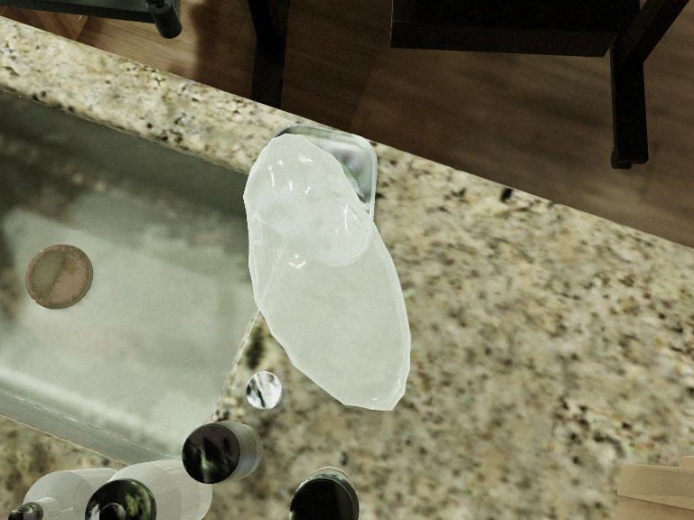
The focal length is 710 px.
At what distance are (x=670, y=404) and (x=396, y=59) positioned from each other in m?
1.397

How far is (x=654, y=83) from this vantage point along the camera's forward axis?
1.997 meters

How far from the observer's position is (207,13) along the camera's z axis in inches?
81.25

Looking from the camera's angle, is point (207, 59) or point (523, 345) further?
point (207, 59)

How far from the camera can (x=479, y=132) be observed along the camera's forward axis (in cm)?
196.3

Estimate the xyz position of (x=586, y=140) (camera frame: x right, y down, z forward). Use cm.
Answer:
(66.7, -33.3, 195.4)

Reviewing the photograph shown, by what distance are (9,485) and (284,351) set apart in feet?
1.211

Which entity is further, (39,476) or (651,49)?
(651,49)

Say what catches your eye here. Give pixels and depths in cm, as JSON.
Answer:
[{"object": "small round cylinder", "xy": [265, 389], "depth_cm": 84.2}]

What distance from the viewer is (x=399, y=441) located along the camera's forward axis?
0.872 meters

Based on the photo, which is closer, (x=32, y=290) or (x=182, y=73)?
(x=32, y=290)

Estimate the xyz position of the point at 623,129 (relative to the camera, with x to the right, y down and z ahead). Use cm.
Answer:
(72.6, -34.2, 184.3)

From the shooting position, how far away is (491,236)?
93.7 cm

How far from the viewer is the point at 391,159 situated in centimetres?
96.6

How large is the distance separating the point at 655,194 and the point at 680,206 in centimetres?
7.3

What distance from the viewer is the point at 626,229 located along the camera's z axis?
940mm

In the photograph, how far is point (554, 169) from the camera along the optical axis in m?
1.934

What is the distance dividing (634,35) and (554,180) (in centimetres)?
41.3
